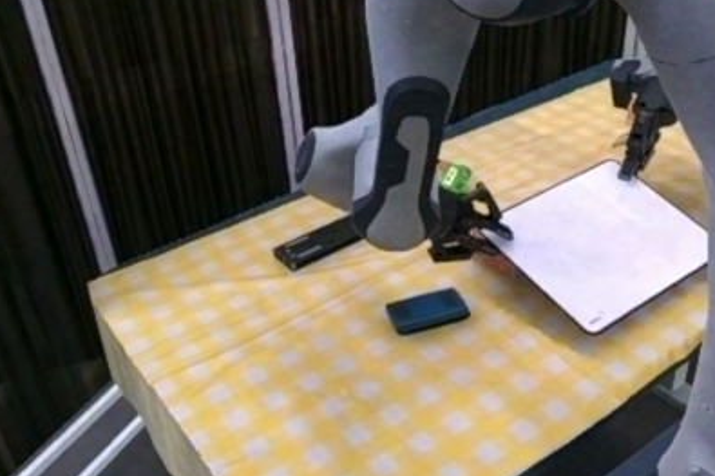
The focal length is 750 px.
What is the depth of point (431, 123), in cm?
69.6
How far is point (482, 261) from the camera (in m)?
1.17
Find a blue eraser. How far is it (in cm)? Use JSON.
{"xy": [419, 321], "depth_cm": 103.2}
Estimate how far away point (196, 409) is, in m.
0.96
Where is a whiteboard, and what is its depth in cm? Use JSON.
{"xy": [638, 254], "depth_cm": 107.3}
